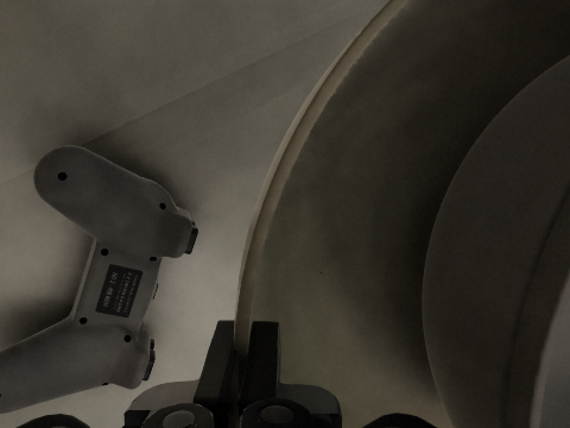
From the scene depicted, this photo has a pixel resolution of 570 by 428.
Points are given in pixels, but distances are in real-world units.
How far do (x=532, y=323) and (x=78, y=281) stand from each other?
27.6 cm

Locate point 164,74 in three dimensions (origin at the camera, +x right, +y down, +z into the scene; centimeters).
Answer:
(-7.2, -8.3, 30.3)

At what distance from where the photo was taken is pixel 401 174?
0.165 meters

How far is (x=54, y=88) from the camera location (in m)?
0.285

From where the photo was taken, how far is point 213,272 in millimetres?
340

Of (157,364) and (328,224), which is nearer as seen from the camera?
(328,224)

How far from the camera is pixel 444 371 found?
13.3 centimetres

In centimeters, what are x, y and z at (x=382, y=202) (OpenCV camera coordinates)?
(3.2, -0.4, 16.5)

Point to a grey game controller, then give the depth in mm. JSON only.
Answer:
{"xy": [146, 232], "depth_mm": 283}

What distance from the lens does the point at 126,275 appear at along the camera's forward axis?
0.961 ft

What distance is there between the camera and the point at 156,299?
1.083ft

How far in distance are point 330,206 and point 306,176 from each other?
0.014 meters

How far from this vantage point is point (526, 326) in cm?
9.9

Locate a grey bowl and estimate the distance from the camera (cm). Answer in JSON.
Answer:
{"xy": [511, 192], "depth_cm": 11.2}

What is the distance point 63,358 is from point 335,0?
27.1 cm

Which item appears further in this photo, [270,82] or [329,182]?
[270,82]

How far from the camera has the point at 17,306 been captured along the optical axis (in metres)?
0.303

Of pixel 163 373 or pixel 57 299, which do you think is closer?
pixel 57 299

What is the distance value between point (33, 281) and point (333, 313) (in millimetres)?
213
